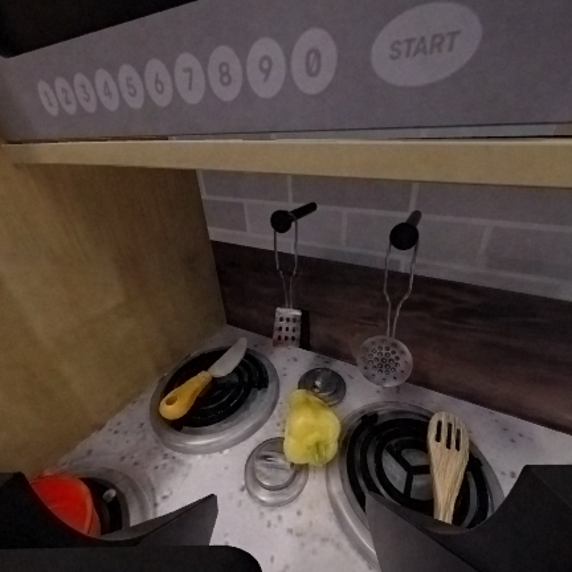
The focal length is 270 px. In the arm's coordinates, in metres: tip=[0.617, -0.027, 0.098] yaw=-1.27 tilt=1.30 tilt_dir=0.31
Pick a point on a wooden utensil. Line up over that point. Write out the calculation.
Wooden utensil: at (442, 476)
Where the gripper would land: (297, 564)
Gap right in the picture: about 0.109 m
Gap up in the picture: about 0.040 m
Picture right, in the arm's axes = (cos(yaw), sin(yaw)) = (cos(-1.27), sin(-1.27)) = (0.296, -0.955)
Picture up, in the arm's axes = (-sin(yaw), cos(yaw)) = (0.955, 0.296)
Move = gap right * picture right + gap up * picture up = 0.109 * (0.296, -0.955) + 0.040 * (0.955, 0.296) = (0.070, -0.092) m
Target = tip + move = (0.617, -0.027) + (0.070, -0.092) = (0.687, -0.119) m
Length of the move = sqrt(0.070^2 + (-0.092)^2) = 0.116 m
Already lined up (within 0.02 m)? 0.116 >= 0.02, so no
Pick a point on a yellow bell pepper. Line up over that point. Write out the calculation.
Yellow bell pepper: at (311, 413)
Where the gripper would land: (297, 564)
Gap right in the picture: about 0.012 m
Gap up in the picture: about 0.073 m
Picture right, in the arm's axes = (cos(yaw), sin(yaw)) = (cos(-1.27), sin(-1.27)) = (0.296, -0.955)
Picture up, in the arm's axes = (-sin(yaw), cos(yaw)) = (0.955, 0.296)
Move = gap right * picture right + gap up * picture up = 0.012 * (0.296, -0.955) + 0.073 * (0.955, 0.296) = (0.073, 0.010) m
Target = tip + move = (0.617, -0.027) + (0.073, 0.010) = (0.690, -0.017) m
Length of the move = sqrt(0.073^2 + 0.010^2) = 0.074 m
Already lined up (within 0.02 m)? 0.074 >= 0.02, so no
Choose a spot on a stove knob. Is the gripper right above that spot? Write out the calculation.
Stove knob: at (273, 470)
Where the gripper would land: (297, 564)
Gap right in the picture: about -0.019 m
Gap up in the picture: about 0.052 m
Picture right, in the arm's axes = (cos(yaw), sin(yaw)) = (cos(-1.27), sin(-1.27)) = (0.296, -0.955)
Picture up, in the arm's axes = (-sin(yaw), cos(yaw)) = (0.955, 0.296)
Move = gap right * picture right + gap up * picture up = -0.019 * (0.296, -0.955) + 0.052 * (0.955, 0.296) = (0.044, 0.034) m
Target = tip + move = (0.617, -0.027) + (0.044, 0.034) = (0.661, 0.007) m
Length of the move = sqrt(0.044^2 + 0.034^2) = 0.056 m
Lined up (within 0.02 m)? 0.056 >= 0.02, so no
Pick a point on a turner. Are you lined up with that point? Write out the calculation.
Turner: at (282, 340)
Where the gripper would land: (297, 564)
Gap right in the picture: about -0.015 m
Gap up in the picture: about 0.149 m
Picture right, in the arm's axes = (cos(yaw), sin(yaw)) = (cos(-1.27), sin(-1.27)) = (0.296, -0.955)
Picture up, in the arm's axes = (-sin(yaw), cos(yaw)) = (0.955, 0.296)
Move = gap right * picture right + gap up * picture up = -0.015 * (0.296, -0.955) + 0.149 * (0.955, 0.296) = (0.138, 0.058) m
Target = tip + move = (0.617, -0.027) + (0.138, 0.058) = (0.755, 0.031) m
Length of the move = sqrt(0.138^2 + 0.058^2) = 0.150 m
Lined up (within 0.02 m)? 0.150 >= 0.02, so no
